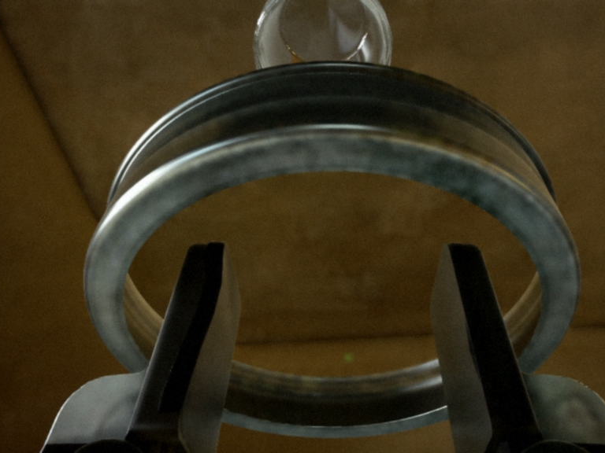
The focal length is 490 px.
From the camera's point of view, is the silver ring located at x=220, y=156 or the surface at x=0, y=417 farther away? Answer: surface at x=0, y=417
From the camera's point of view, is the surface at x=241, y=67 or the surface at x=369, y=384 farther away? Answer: surface at x=241, y=67
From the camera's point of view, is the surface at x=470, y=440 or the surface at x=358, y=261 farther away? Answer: surface at x=358, y=261
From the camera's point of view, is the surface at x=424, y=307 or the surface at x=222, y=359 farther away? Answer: surface at x=424, y=307
